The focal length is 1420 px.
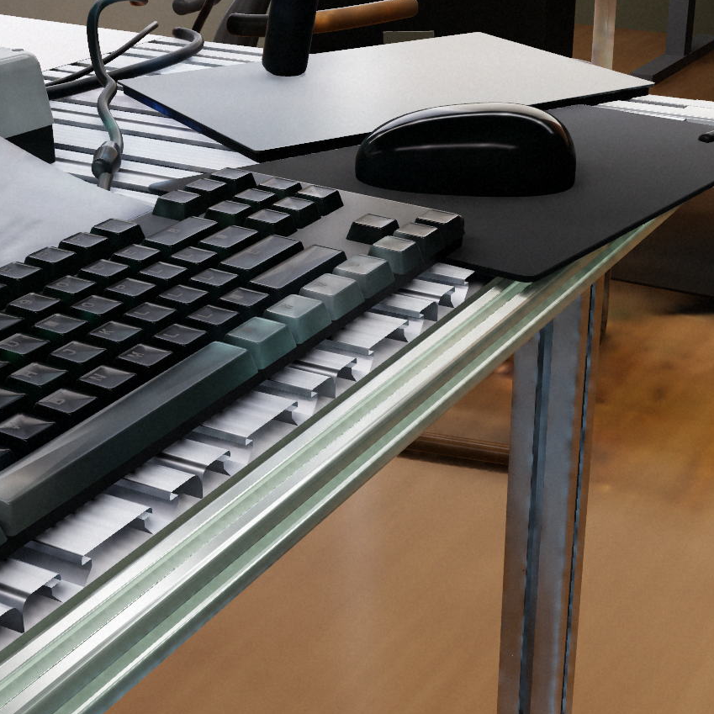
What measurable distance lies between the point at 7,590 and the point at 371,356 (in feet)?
0.609

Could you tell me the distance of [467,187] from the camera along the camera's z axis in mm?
662

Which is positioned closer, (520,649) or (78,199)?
(78,199)

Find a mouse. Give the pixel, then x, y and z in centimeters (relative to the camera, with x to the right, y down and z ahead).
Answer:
(461, 150), at (4.8, -9.5, 65.9)

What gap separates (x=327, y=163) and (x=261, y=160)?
35 millimetres

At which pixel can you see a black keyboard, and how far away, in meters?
(156, 353), 0.447 meters

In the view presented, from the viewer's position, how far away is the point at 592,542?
179.8cm

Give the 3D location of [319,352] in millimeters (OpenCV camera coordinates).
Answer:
(-13, -1, 507)

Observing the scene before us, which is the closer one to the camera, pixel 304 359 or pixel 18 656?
pixel 18 656

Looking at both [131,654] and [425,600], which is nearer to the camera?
[131,654]

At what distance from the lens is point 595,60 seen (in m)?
1.913

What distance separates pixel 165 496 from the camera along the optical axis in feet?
1.365

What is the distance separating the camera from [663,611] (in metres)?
1.655

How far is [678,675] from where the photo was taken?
1543 millimetres

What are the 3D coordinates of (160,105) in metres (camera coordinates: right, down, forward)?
(-0.112, -0.143, 0.816)

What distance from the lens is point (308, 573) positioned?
1.733 metres

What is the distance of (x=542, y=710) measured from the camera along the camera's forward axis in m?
0.930

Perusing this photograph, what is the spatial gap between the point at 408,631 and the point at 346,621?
2.90 inches

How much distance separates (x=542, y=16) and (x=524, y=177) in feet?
4.215
